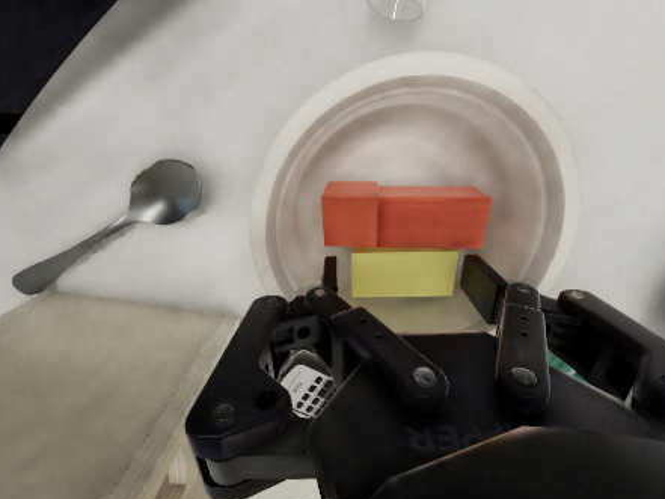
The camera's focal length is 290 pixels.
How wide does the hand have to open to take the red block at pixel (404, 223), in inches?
1.4 inches
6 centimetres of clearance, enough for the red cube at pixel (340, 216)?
yes
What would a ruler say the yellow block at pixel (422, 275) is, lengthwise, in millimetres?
59 millimetres
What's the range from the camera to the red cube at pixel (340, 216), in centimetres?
15.6 centimetres
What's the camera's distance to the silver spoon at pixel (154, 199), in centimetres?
18.9 centimetres
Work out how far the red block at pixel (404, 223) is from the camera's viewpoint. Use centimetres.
16.1 centimetres
